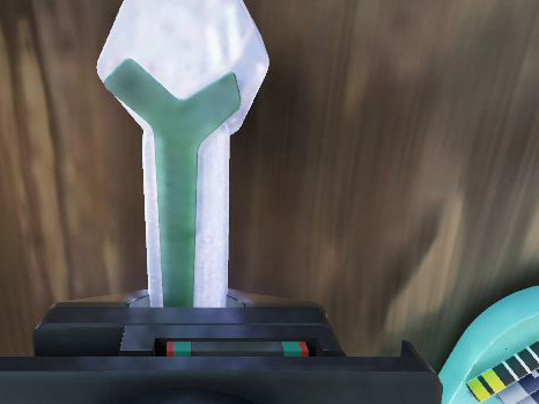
gripper centering move for the black yellow battery at column 508, row 374 (inches) = right: 5.6 and down: 1.8
the black yellow battery at column 508, row 374 forward offset from the gripper tips along the gripper's axis (inches) = 1.1
